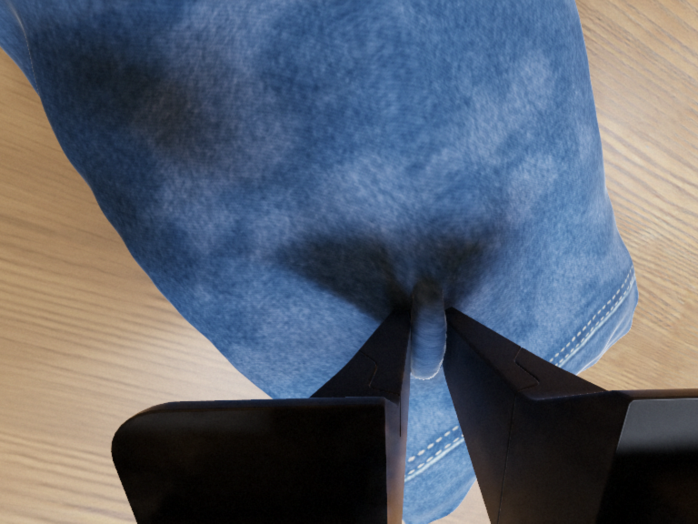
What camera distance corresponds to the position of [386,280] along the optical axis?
10.1 centimetres

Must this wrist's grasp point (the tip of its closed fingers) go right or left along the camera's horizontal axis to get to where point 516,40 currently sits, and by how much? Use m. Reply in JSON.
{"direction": "right", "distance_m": 0.033}

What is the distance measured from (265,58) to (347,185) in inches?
1.46

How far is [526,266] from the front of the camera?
4.97 inches

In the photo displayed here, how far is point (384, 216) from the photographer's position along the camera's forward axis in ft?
0.33

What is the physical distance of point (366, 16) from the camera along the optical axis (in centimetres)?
8.9

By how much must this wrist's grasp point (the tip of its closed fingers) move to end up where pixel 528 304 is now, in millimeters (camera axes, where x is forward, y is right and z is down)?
(26, 52, -2)

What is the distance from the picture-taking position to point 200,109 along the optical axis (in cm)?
9.4

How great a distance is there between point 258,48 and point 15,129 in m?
0.14

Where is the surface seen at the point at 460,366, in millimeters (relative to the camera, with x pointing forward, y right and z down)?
(82, 28, 26)

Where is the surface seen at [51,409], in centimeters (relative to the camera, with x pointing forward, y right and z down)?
(19.9, -15.4, 7.8)

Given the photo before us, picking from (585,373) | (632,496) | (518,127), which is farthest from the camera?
(585,373)

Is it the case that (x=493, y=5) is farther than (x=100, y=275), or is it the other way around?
(x=100, y=275)

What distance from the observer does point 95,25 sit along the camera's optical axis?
0.301ft

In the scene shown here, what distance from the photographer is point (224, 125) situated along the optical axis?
0.10m

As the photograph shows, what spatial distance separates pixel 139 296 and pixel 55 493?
0.13 m

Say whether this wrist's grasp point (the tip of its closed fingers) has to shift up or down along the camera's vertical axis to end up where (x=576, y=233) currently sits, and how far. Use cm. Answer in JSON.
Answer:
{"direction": "up", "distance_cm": 3.2}

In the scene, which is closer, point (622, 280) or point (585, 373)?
point (622, 280)

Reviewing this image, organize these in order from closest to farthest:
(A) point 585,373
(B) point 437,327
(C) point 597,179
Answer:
(B) point 437,327 → (C) point 597,179 → (A) point 585,373

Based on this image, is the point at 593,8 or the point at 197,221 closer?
the point at 197,221

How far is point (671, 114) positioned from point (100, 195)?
10.77 inches

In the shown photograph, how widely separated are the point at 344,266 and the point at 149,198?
5.9 cm

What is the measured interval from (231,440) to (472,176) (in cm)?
9.4

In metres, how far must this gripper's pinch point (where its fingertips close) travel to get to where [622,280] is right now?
0.12

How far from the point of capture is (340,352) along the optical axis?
0.392ft

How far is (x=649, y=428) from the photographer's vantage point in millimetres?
32

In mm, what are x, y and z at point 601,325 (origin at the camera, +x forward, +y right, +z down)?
(154, 124, 31)
